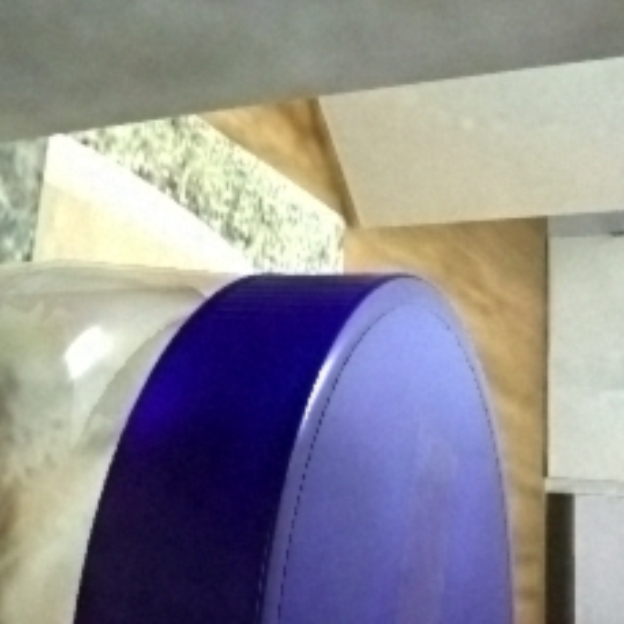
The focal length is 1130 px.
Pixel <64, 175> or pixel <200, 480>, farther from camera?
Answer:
pixel <64, 175>
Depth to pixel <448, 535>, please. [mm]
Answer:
~190 millimetres
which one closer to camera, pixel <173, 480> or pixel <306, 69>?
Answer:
pixel <173, 480>
